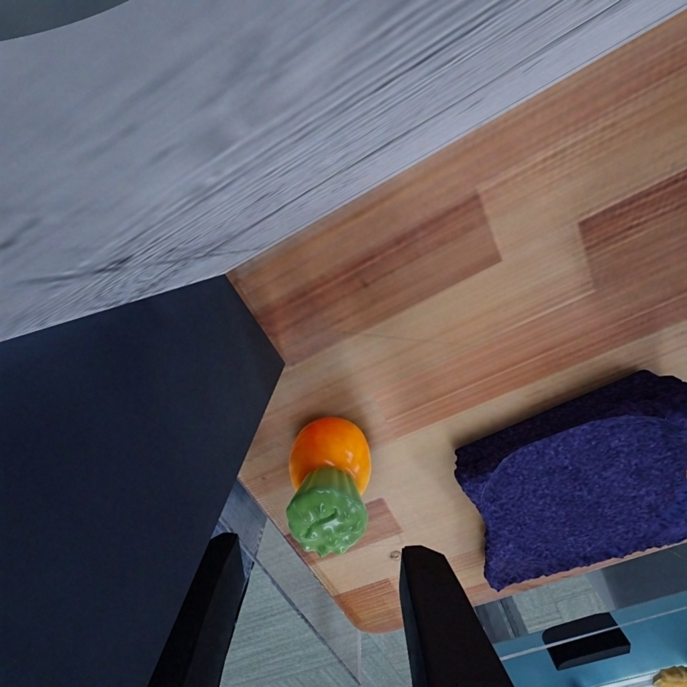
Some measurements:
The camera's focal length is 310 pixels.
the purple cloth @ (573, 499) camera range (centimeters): 14.5
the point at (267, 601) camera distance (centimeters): 99.9
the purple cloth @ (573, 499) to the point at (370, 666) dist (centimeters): 146.4
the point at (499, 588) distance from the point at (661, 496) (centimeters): 9.4
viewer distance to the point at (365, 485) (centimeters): 13.7
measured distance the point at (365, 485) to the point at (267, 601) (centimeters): 119.3
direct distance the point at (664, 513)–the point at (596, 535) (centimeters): 3.1
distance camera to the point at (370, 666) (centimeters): 111.0
